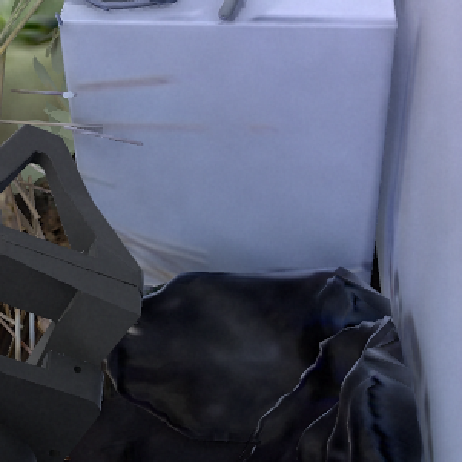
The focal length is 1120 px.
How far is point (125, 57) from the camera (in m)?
0.649
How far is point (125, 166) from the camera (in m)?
0.704
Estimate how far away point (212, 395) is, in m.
0.674
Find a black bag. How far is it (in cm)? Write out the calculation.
Pixel: (201, 336)
Edge pixels: (149, 412), (312, 268)
Size in pixels = sqrt((312 - 149)**2 + (412 - 268)**2) = 217 px
Real size ~ 13.8 cm
Depth = focal length * real size / size in pixels = 1120 * 13.8 / 217 = 71.2 cm
